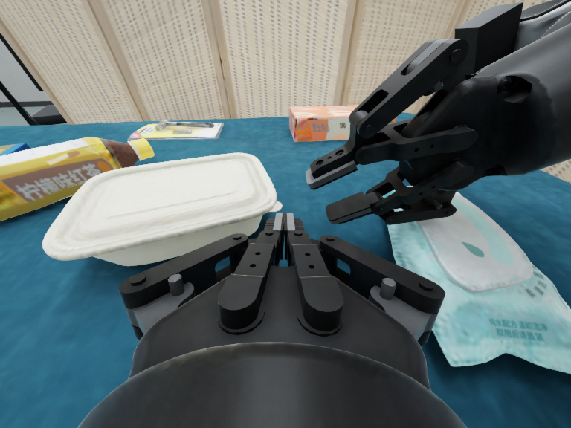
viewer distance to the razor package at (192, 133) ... 43.9 cm
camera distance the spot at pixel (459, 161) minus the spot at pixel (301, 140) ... -28.4 cm
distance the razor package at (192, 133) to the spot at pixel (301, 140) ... 25.1 cm
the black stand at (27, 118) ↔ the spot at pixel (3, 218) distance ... 100.5 cm
